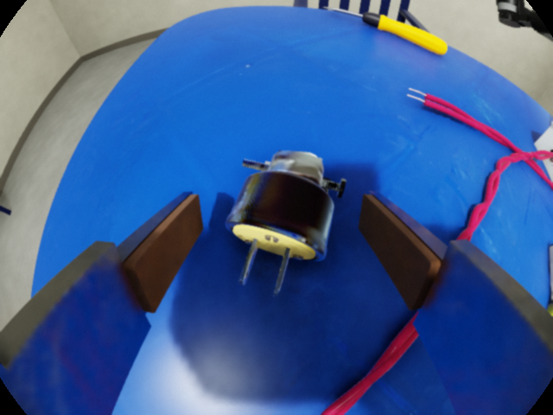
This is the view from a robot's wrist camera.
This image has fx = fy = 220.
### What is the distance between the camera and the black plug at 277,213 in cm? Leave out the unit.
6.6

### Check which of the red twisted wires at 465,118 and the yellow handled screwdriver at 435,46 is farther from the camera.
yellow handled screwdriver

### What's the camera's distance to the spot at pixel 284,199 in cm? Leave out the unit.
6.8

